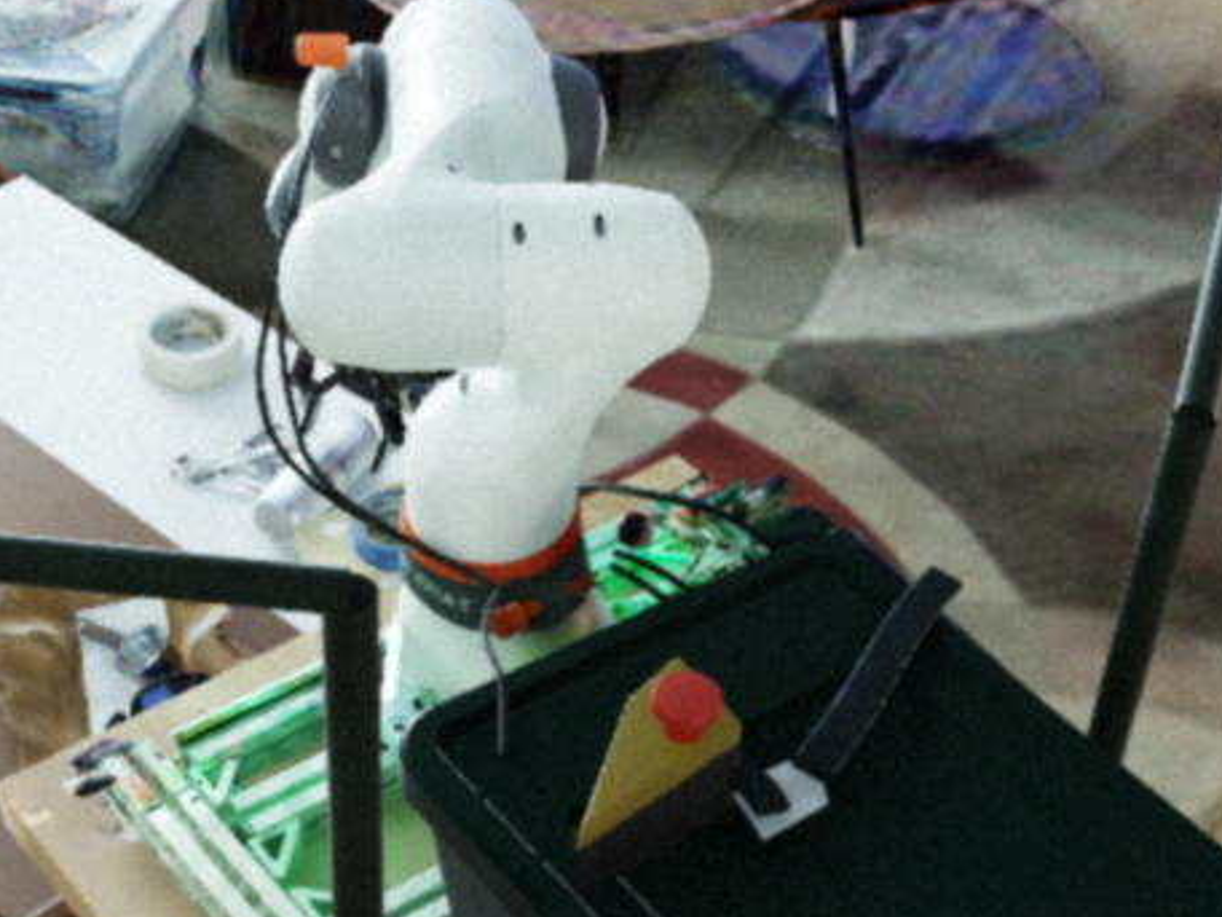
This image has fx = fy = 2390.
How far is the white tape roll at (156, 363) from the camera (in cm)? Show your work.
Actual size ~ 10.8 cm
Opposite edges: (137, 344), (243, 344)
Size in the image = 243 - 137 = 106 px
Depth = focal length * actual size / size in the image = 2390 * 10.8 / 106 = 243.5 cm
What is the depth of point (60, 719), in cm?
206.1
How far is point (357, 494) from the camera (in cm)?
232.5
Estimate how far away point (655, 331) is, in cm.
140.5
